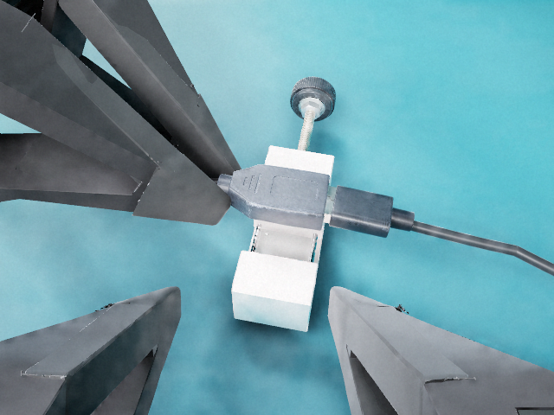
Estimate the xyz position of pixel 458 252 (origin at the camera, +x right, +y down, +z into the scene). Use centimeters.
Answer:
(6.8, 1.7, 20.4)

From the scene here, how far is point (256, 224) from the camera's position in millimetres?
194

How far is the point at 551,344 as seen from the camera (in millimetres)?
184

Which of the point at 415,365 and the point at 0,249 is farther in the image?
the point at 0,249

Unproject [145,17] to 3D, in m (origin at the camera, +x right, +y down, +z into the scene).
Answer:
(-0.039, -0.057, 0.163)

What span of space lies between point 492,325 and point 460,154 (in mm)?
80

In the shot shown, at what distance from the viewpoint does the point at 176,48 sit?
270 millimetres

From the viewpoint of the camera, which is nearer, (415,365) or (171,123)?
(415,365)

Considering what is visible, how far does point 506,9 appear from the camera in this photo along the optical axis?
303mm

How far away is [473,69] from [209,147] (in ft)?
0.53

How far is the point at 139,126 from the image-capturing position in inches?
5.89

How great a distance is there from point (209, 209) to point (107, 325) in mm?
59

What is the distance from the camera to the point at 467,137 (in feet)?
0.79

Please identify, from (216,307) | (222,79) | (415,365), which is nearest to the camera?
(415,365)

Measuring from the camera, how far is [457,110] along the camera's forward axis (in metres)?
0.25

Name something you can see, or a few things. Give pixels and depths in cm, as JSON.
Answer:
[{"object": "thin dark cable", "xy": [479, 243], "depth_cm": 16.7}, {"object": "black usb plug", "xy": [355, 209], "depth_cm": 16.6}, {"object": "dark grey connector", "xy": [254, 189], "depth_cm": 16.8}, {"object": "white block clamp", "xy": [292, 261], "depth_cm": 17.1}]

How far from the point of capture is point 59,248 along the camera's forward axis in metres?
0.20

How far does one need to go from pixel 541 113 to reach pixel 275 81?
0.12 metres
